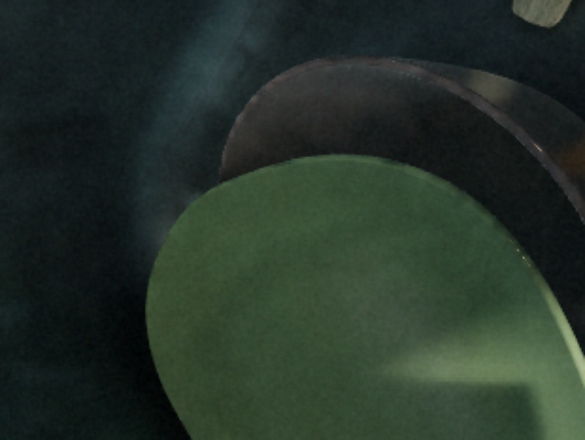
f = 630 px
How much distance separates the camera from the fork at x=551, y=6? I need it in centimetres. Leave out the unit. 25.4
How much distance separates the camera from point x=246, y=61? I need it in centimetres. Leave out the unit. 34.6
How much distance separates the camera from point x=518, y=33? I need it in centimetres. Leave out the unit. 26.7
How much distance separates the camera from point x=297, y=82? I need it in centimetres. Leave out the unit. 21.5
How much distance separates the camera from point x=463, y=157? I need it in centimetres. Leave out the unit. 27.0
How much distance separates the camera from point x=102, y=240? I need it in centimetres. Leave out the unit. 37.3
